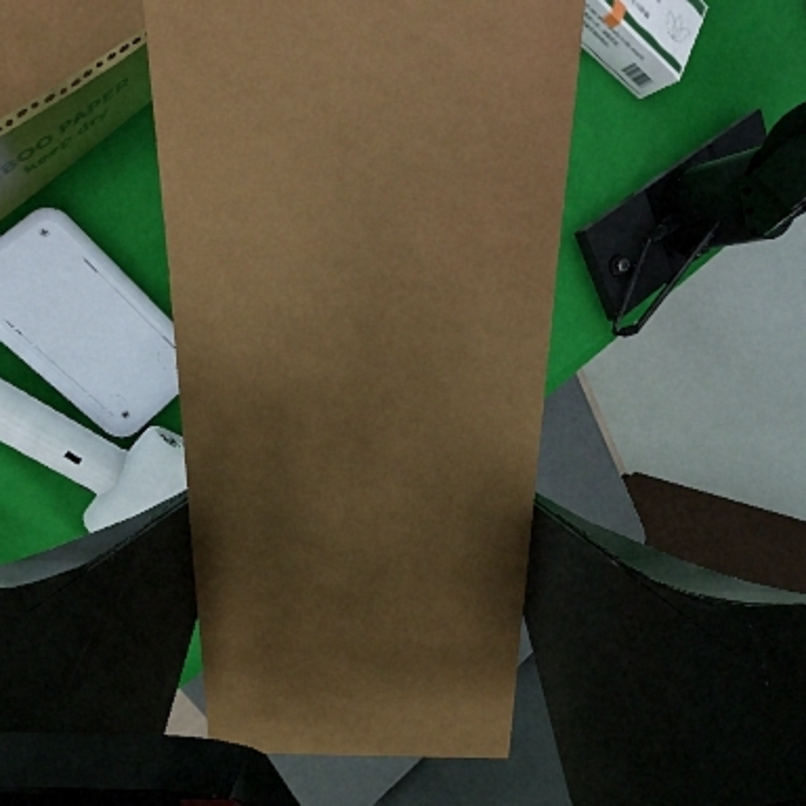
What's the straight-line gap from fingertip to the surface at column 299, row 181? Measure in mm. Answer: Around 77 millimetres to the surface at column 299, row 181.
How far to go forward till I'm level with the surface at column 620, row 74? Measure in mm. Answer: That'd be 354 millimetres.
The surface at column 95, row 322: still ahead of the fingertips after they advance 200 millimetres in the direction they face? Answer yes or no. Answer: No
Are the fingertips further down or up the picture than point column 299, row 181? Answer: In the picture, the fingertips appear further down.
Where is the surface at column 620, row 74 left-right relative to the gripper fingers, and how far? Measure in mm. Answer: For the surface at column 620, row 74: 181 millimetres to the right.
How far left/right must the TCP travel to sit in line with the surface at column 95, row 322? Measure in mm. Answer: 136 millimetres to the left to line up with the surface at column 95, row 322.
